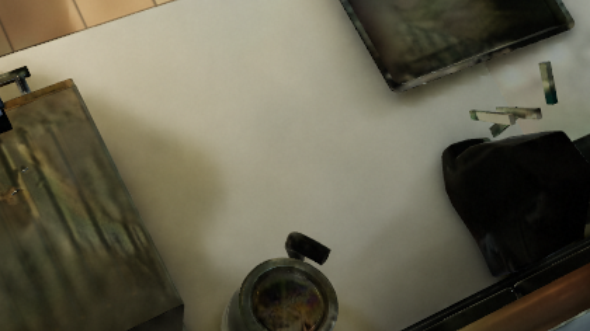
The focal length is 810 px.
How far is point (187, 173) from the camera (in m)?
1.23
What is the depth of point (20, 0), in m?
2.24
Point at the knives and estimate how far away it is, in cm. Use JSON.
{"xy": [502, 115], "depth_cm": 111.6}
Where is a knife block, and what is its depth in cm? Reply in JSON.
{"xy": [490, 181], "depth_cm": 119.2}
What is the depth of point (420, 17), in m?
1.39
